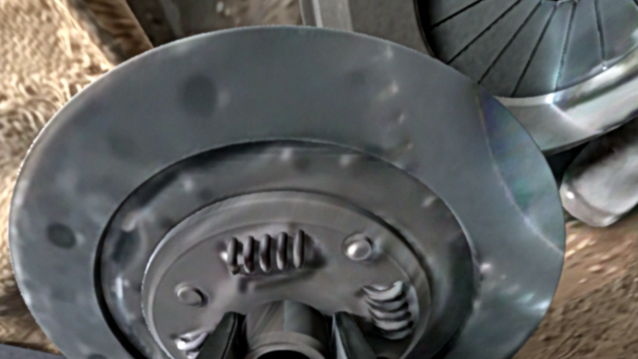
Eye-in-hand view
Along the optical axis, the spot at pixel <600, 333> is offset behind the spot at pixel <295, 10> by 14.7 cm.
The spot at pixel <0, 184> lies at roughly 14.9 cm from the camera.
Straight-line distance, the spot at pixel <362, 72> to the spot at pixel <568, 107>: 15.4 cm.
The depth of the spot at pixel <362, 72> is 6.3 cm.
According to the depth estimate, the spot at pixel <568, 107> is 15.9 cm from the camera.
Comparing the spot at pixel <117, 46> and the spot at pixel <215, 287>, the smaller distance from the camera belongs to the spot at pixel <215, 287>.
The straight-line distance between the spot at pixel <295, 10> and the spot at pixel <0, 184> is 20.3 cm.
